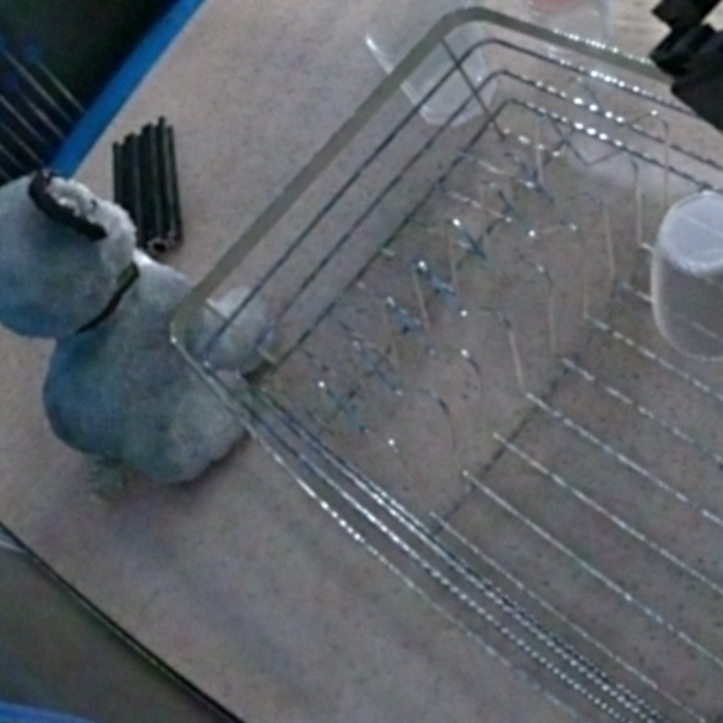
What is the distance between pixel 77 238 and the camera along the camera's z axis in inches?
20.14

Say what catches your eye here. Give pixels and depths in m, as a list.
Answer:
- black aluminium profile bar (133,172): 0.790 m

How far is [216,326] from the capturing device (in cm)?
62.4

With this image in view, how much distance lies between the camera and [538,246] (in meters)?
0.601

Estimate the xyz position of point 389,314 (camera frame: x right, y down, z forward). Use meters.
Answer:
(0.020, -0.033, 0.630)

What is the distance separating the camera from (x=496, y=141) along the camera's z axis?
656mm

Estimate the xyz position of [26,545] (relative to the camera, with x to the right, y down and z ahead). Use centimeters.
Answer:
(-27.5, 15.8, 70.6)

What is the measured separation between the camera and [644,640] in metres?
0.465

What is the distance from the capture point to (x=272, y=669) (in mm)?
551

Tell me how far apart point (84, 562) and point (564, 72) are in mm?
522

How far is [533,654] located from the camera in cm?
40.8

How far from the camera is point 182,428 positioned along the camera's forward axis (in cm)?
59.9
